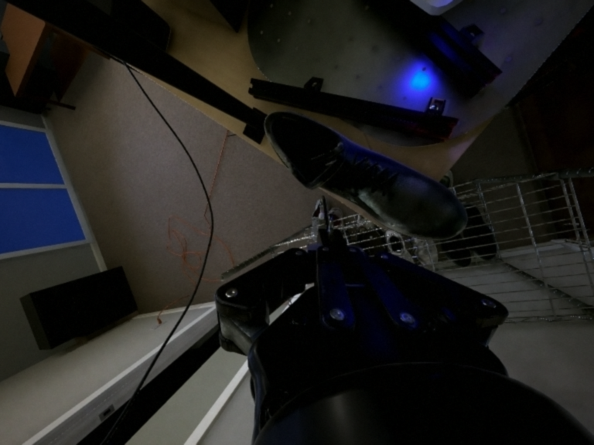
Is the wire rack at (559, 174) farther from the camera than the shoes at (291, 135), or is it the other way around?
the wire rack
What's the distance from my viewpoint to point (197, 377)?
about 103.6 cm
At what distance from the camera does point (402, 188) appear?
about 23.3 cm
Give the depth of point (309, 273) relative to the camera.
about 11.6 cm
